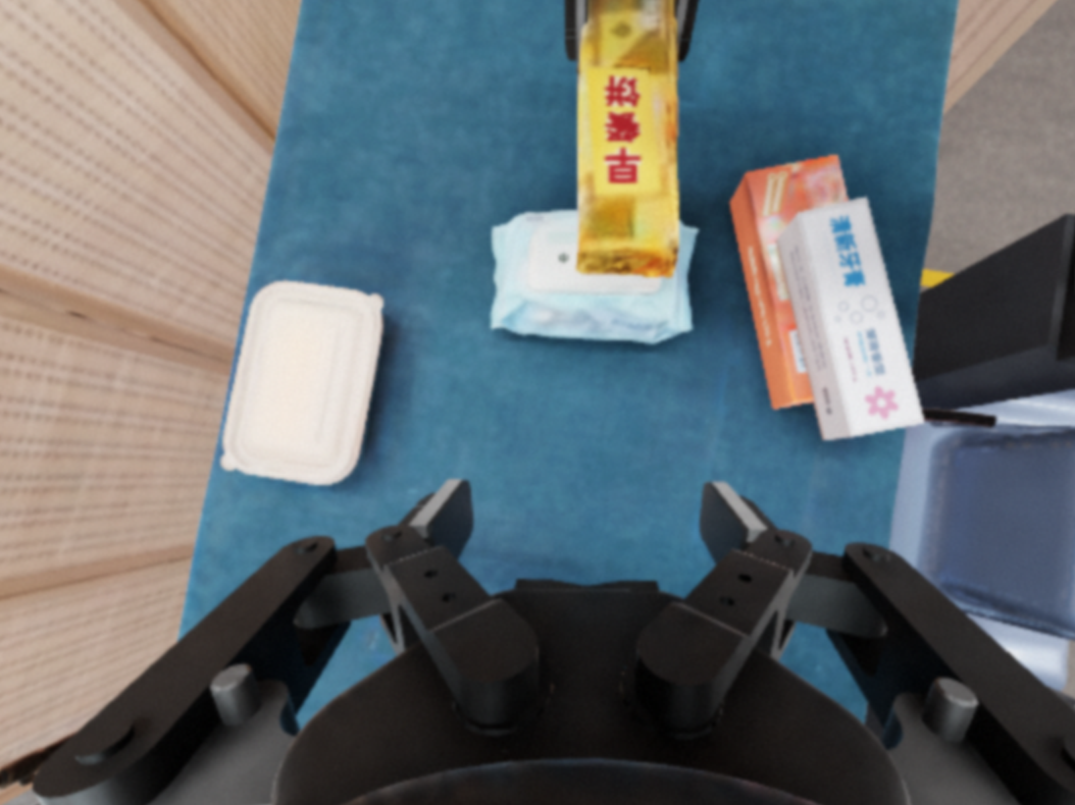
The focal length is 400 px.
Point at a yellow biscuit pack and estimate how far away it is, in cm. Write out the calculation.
Location: (625, 170)
Opposite edges: (577, 122), (676, 123)
Apparent size = √((676 − 577)² + (123 − 122)²) = 99 px
Real size ≈ 5.7 cm
Depth = focal length × real size / apparent size = 400 × 5.7 / 99 = 23.0 cm
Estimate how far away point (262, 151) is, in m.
0.911
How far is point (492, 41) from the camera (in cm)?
43.6
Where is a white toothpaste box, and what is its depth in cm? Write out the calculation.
Location: (851, 365)
Opposite edges: (818, 208), (874, 432)
Apparent size = √((874 − 818)² + (432 − 208)²) = 231 px
Real size ≈ 19.2 cm
Depth = focal length × real size / apparent size = 400 × 19.2 / 231 = 33.2 cm
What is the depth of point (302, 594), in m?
0.084
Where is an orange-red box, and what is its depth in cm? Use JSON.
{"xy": [772, 314], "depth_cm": 37.5}
